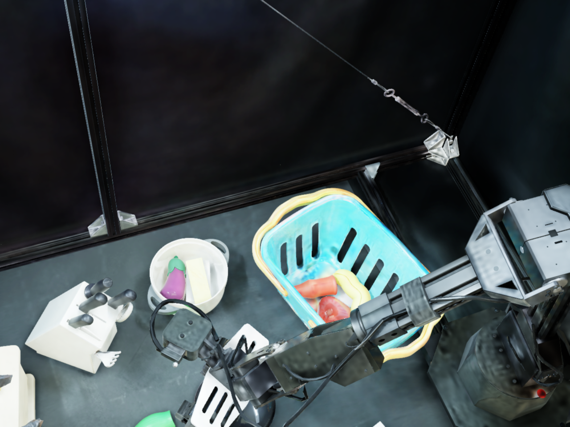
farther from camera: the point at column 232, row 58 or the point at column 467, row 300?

The point at column 232, row 58

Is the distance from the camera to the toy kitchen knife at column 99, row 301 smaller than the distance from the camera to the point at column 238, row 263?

Yes

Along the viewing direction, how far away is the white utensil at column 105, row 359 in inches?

Around 41 in

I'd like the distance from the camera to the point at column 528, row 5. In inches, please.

Around 43 in

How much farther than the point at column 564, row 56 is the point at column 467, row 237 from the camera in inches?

Around 11 in

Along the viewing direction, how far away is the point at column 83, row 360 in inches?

Around 42 in

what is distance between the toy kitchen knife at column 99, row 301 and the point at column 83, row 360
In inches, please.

Around 5 in

